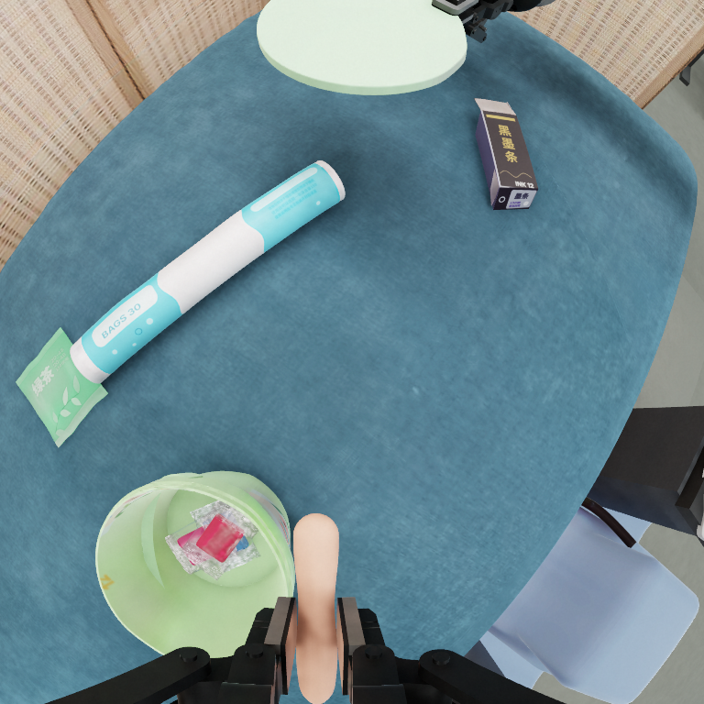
how much do we shift the wrist sideways to center the fingers on the green flat packet seen at [52, 368]
No need to be exact. Answer: Left by 29 cm.
Measured only along the gripper's pointing direction, how far away from the fingertips is the green flat packet seen at [52, 368]? No need to be exact. Answer: About 22 cm.
